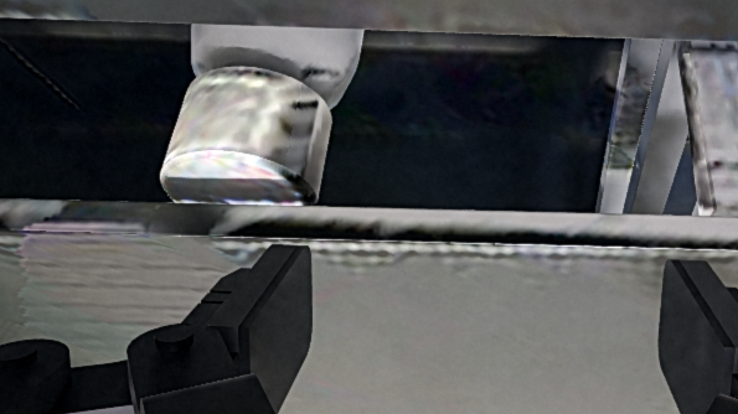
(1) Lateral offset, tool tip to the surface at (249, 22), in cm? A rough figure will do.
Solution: Roughly 5 cm to the left for the surface at (249, 22).
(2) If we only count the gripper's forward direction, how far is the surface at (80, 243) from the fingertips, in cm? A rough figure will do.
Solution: 5 cm more.
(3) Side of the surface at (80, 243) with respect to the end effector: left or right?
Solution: Left, no doubt.
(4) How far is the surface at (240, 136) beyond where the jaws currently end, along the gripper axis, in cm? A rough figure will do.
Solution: Roughly 6 cm.
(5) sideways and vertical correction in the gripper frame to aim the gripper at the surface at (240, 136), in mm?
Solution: Aligning the claw with the surface at (240, 136) in the end effector's frame takes 66 mm to the left and 18 mm up.
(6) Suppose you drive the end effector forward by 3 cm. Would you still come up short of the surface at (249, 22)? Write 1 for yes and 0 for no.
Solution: 0
